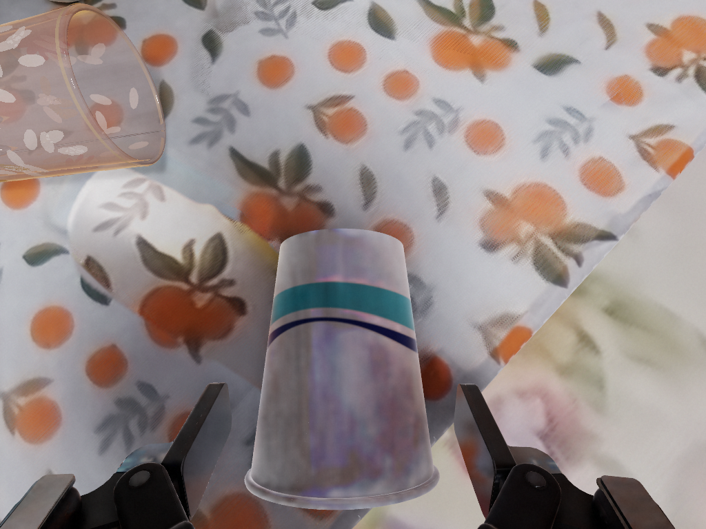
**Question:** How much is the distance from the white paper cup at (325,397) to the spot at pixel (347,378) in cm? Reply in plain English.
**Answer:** The straight-line distance between the white paper cup at (325,397) and the spot at pixel (347,378) is 0.9 cm.

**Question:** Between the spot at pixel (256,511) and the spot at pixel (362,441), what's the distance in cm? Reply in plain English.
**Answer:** The actual distance between the spot at pixel (256,511) and the spot at pixel (362,441) is close to 9.1 cm.

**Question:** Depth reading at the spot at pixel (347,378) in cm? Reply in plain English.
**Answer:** The distance between the camera and the spot at pixel (347,378) comes out to 11.4 cm.

